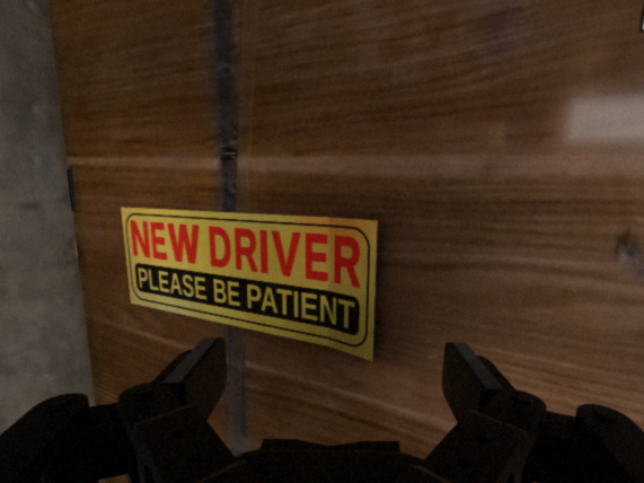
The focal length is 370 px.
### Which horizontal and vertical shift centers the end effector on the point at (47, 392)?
319 millimetres to the left and 151 millimetres down.

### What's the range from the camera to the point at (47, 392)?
406 millimetres.

